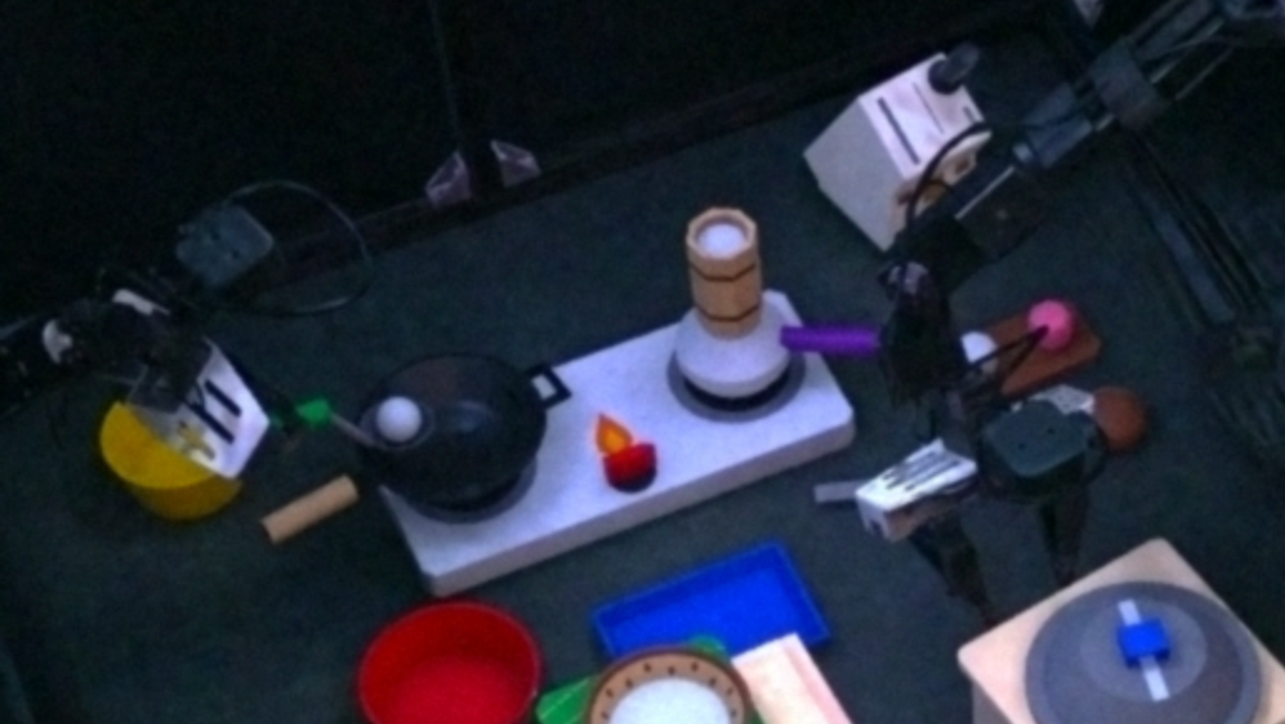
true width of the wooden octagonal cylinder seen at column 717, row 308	4 cm
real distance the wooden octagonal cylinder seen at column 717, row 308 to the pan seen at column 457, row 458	19 cm
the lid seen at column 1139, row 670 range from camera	207 cm
